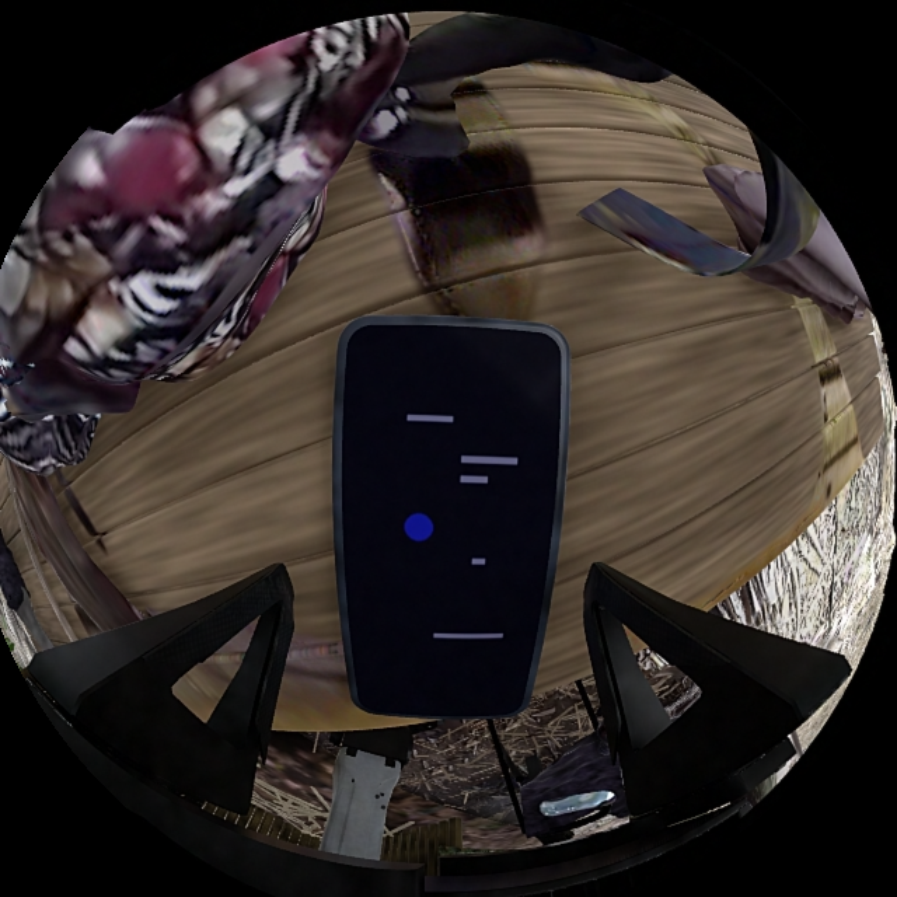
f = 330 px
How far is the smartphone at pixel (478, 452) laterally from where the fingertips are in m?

0.014 m right

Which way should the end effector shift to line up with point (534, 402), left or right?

right

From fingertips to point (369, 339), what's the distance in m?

0.082 m

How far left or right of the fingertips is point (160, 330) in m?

0.080 m left

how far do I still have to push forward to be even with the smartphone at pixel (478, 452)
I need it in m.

0.027 m

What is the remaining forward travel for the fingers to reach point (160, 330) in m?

0.006 m

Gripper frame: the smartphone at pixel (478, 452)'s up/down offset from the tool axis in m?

0.033 m up

